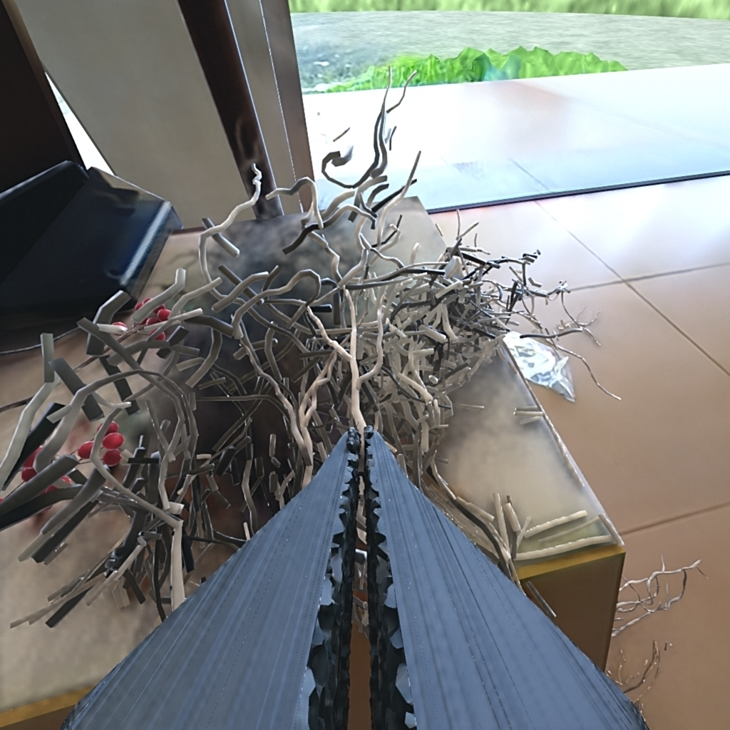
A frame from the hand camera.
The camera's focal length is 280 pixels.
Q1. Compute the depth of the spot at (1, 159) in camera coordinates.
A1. 29.2 cm

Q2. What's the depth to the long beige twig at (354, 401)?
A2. 11.2 cm

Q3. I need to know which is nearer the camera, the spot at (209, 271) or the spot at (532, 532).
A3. the spot at (532, 532)

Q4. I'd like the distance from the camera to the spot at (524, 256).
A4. 21.5 cm

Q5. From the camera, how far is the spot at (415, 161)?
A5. 21.2 cm

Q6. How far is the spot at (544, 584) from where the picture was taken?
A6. 14.6 cm

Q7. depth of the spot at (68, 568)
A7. 14.9 cm

